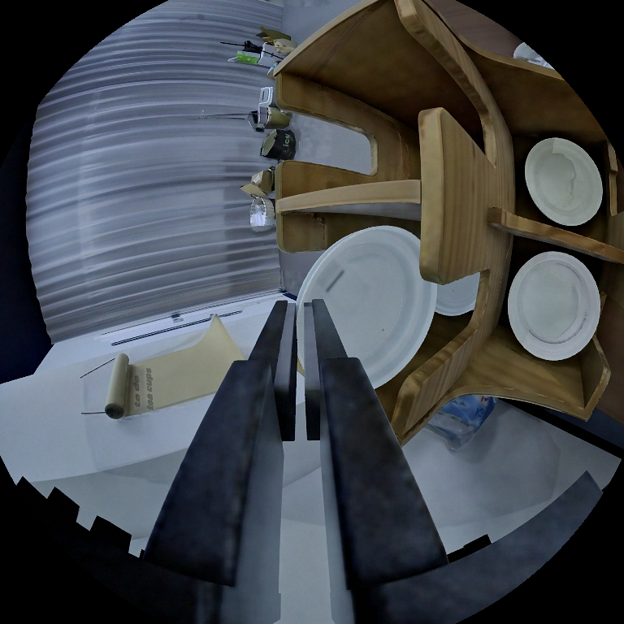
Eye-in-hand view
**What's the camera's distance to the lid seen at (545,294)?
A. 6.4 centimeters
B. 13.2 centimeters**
B

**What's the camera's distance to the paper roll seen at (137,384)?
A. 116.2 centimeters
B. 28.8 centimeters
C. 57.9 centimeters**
C

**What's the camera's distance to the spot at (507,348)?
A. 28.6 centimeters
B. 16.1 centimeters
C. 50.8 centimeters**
B

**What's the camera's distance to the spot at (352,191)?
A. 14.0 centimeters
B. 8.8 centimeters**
B

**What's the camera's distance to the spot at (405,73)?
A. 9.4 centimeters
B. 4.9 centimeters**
A

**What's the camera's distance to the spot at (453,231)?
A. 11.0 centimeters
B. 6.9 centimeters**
B

